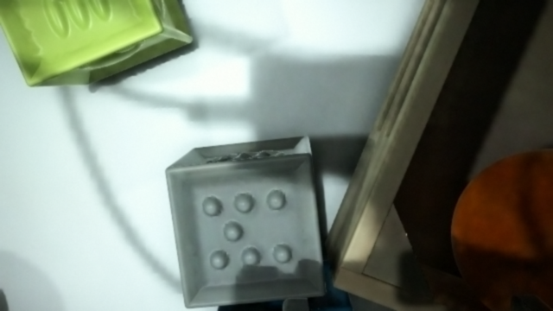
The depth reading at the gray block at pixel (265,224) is 8.0 inches.
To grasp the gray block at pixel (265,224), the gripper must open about 2.1 inches.
